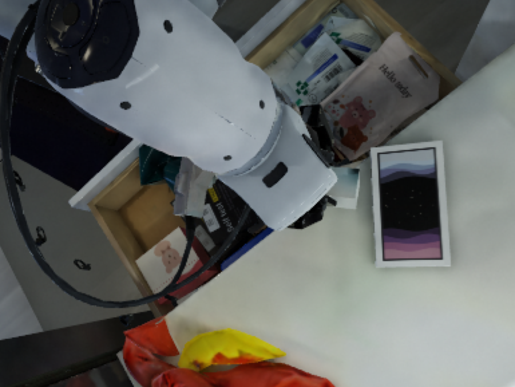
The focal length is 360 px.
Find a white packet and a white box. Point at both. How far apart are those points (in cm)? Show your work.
White packet: at (365, 43), depth ≈ 74.4 cm
White box: at (399, 210), depth ≈ 51.9 cm
Gap in the image plane ≈ 35.8 cm
Depth gap = 74.4 − 51.9 = 22.5 cm
Distance = √(gap in the image plane² + depth gap²) = √(35.8² + 22.5²) = 42.3 cm
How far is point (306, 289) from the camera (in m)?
0.576
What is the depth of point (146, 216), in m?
0.904
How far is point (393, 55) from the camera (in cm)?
67.8
